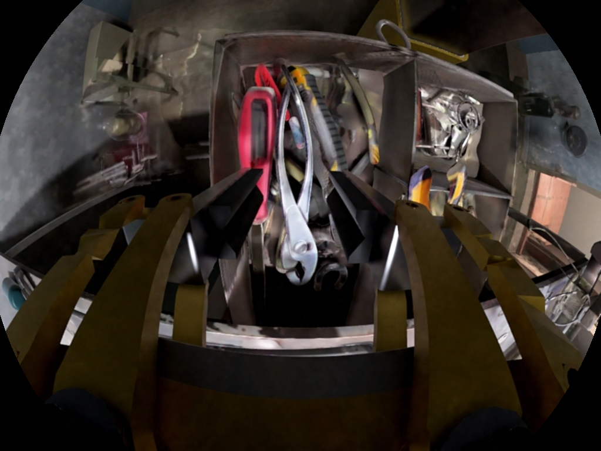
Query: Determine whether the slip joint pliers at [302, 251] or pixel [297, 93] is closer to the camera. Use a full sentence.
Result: Between the slip joint pliers at [302, 251] and pixel [297, 93], the one that comes first in depth is pixel [297, 93].
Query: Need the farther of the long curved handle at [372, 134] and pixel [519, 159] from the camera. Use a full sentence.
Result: Between the long curved handle at [372, 134] and pixel [519, 159], the more distant from the lens is pixel [519, 159].
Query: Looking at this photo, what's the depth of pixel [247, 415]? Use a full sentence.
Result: In this image, the depth of pixel [247, 415] is roughly 14 millimeters.
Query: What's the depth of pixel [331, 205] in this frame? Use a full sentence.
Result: Relative to the camera, pixel [331, 205] sits at a depth of 118 millimeters.
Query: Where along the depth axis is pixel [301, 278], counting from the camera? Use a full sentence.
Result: The camera sees pixel [301, 278] at a depth of 263 millimeters.
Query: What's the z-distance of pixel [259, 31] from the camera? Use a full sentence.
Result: The range from the camera to pixel [259, 31] is 114 millimeters.
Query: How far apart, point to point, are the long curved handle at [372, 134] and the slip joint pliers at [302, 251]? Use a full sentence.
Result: The segment joining the long curved handle at [372, 134] and the slip joint pliers at [302, 251] has a length of 127 millimeters.
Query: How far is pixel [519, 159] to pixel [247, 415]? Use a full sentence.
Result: Measured point to point, pixel [519, 159] and pixel [247, 415] are 1947 millimeters apart.
